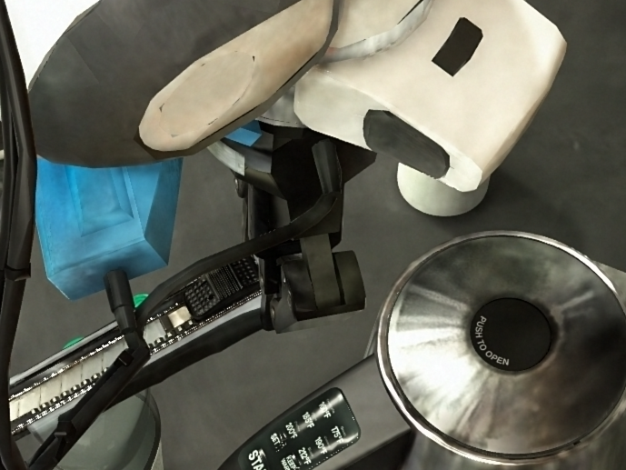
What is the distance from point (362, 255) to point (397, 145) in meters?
0.540

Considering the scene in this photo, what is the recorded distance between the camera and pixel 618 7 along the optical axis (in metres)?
1.365

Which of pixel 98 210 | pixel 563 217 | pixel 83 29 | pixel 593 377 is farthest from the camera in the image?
pixel 563 217

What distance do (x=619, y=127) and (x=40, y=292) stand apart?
1.149 feet

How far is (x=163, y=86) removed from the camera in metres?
0.618

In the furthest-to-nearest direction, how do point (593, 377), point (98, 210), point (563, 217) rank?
point (563, 217) > point (593, 377) > point (98, 210)

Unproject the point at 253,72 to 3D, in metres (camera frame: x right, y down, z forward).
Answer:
(-0.017, -0.047, 0.647)

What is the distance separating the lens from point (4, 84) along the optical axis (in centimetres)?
57.7

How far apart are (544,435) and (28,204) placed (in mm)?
433

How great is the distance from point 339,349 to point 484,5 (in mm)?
522

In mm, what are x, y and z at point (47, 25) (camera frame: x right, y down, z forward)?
(-72, -56, 609)

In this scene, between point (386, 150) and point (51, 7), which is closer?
point (51, 7)

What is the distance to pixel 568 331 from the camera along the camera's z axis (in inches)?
38.68

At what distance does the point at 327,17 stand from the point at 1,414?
5.92 inches

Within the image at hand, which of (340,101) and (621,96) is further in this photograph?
(621,96)

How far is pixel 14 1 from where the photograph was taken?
0.614 meters

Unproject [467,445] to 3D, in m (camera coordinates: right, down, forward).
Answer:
(0.066, 0.089, 0.961)

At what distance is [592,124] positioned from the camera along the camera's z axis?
52.11 inches

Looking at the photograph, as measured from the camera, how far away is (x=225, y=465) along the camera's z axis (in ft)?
3.294

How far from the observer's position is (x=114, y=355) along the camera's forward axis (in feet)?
3.020

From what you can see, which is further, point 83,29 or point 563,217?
point 563,217

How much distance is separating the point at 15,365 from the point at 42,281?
54 mm

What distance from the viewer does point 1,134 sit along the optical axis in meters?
2.326
